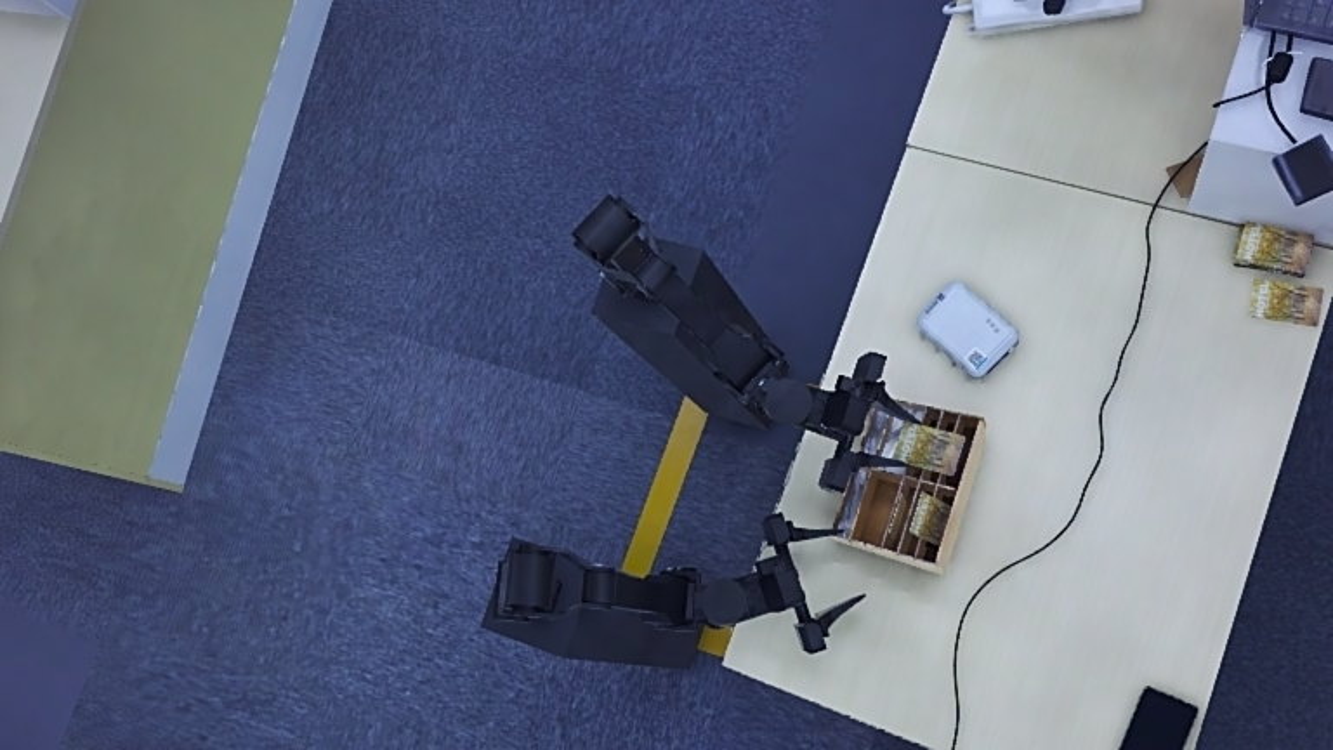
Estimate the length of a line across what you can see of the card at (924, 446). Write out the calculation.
Physical size ≈ 8.3 cm
Edges: (899, 440), (959, 456)
Size in the image = √((959 − 899)² + (456 − 440)²) = 62 px
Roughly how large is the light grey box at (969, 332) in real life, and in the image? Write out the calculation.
Physical size ≈ 12.6 cm
Edges: (933, 299), (1001, 360)
Size in the image = √((1001 − 933)² + (360 − 299)²) = 91 px
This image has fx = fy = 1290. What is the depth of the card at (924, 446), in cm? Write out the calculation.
Depth = focal length × physical size ÷ size in the image = 1290 × 8.3 ÷ 62 = 172.7 cm
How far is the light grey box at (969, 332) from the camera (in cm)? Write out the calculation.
Depth = focal length × physical size ÷ size in the image = 1290 × 12.6 ÷ 91 = 178.6 cm
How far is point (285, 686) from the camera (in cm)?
276.7
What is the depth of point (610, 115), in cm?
288.6
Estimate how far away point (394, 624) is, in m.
2.733
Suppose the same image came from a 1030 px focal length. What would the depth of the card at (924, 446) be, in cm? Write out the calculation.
Depth = focal length × physical size ÷ size in the image = 1030 × 8.3 ÷ 62 = 137.9 cm
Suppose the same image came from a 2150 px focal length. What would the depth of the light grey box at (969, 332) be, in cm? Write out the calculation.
Depth = focal length × physical size ÷ size in the image = 2150 × 12.6 ÷ 91 = 297.7 cm
